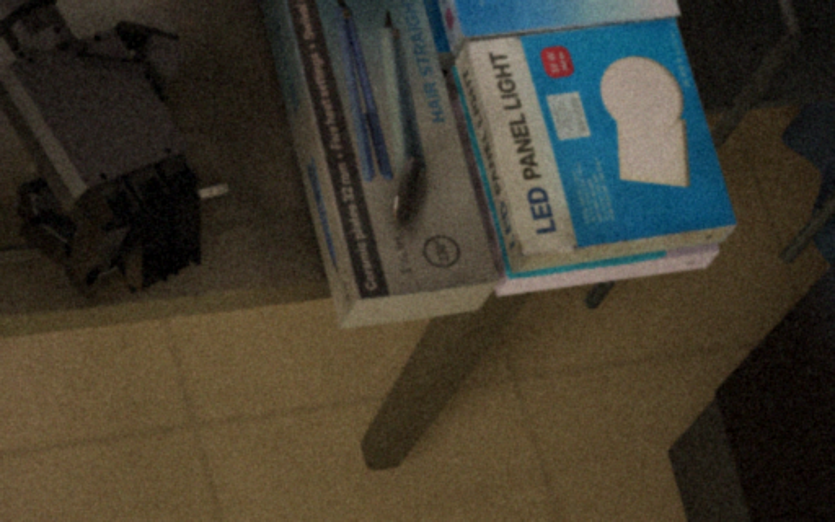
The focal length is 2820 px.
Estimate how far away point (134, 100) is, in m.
1.926
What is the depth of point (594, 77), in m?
2.086
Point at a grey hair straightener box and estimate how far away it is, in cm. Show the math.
Location: (390, 90)
Edge pixels: (302, 171), (457, 132)
Size in pixels = √((457 − 302)² + (171 − 132)²) = 160 px
Physical size ≈ 11.7 cm
Distance from the camera = focal length × physical size / size in pixels = 2820 × 11.7 / 160 = 206.2 cm
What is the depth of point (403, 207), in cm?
200.3
